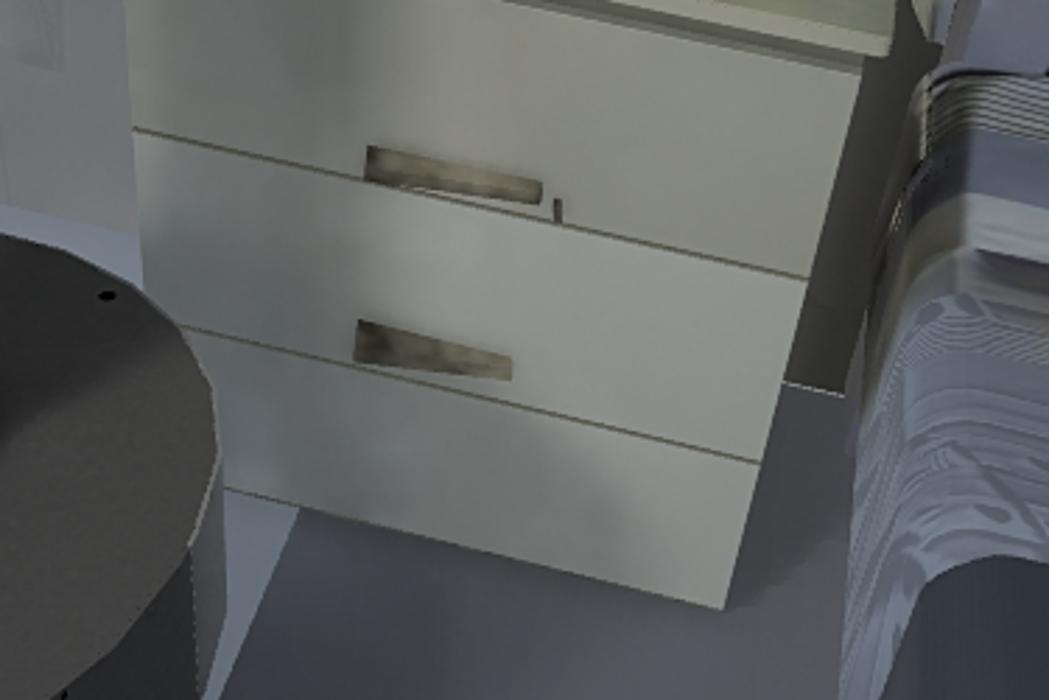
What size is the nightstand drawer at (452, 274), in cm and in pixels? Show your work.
True span ≈ 54.8 cm
Opposite edges: (137, 199), (788, 354)
Apparent span = sqrt((788 - 137)^2 + (354 - 199)^2) = 669 px
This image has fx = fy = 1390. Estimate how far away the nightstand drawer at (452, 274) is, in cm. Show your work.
Depth = focal length * true span / apparent span = 1390 * 54.8 / 669 = 113.9 cm
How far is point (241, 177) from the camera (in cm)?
111.1
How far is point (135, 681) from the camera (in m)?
0.775
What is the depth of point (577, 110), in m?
1.017
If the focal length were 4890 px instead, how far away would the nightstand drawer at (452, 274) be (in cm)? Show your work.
Depth = focal length * true span / apparent span = 4890 * 54.8 / 669 = 400.6 cm
